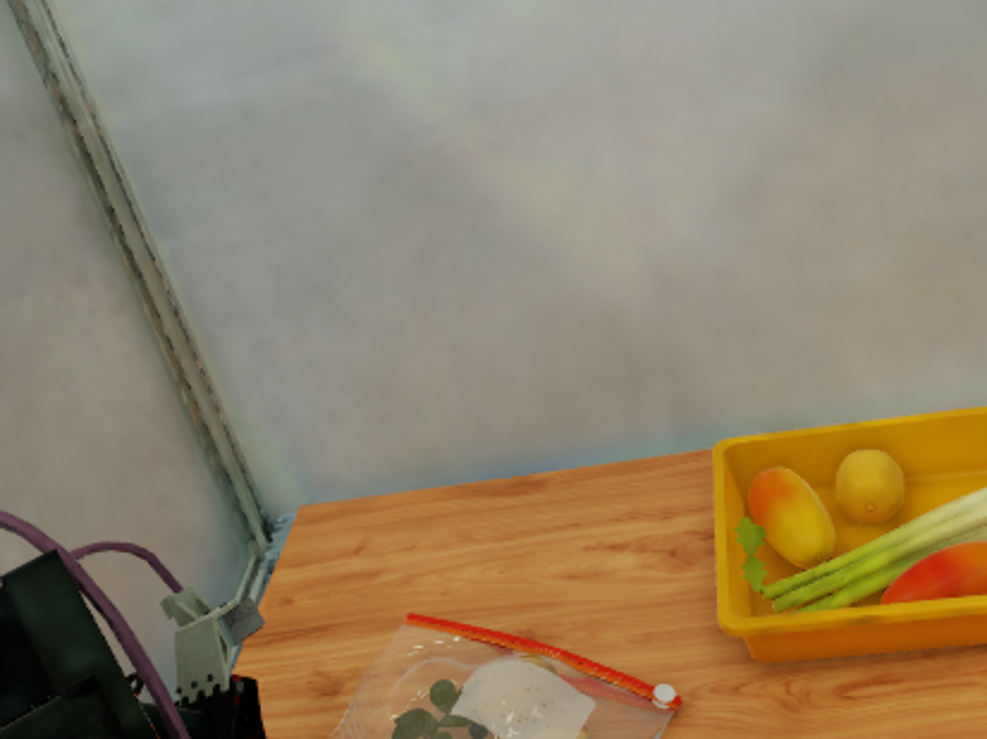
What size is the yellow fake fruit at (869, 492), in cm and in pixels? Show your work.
Real size ≈ 6.5 cm
Endpoints: (869, 449), (869, 520)
Size in the image = 520 - 449 = 71 px
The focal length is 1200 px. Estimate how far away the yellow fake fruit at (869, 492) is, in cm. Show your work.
Depth = focal length × real size / size in the image = 1200 × 6.5 / 71 = 109.9 cm
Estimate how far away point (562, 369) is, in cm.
125.4
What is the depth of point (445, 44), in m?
1.09
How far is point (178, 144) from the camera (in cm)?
115.1
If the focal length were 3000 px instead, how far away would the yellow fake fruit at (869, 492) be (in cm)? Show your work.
Depth = focal length × real size / size in the image = 3000 × 6.5 / 71 = 274.6 cm
